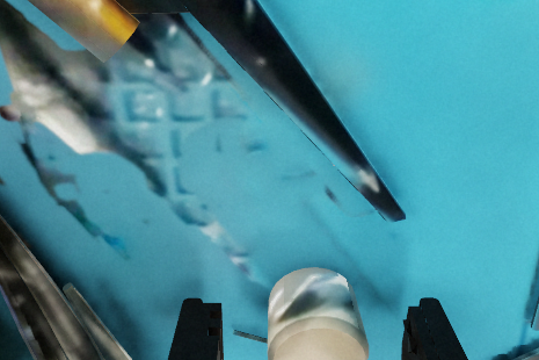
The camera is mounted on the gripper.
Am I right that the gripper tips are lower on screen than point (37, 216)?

yes

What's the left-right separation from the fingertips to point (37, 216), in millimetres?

53 mm left

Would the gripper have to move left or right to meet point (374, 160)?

right

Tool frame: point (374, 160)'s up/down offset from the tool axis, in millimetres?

32 mm up

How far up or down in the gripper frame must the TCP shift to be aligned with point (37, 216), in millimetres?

20 mm up

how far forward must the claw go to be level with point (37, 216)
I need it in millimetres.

10 mm

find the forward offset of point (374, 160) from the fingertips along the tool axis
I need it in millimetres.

10 mm

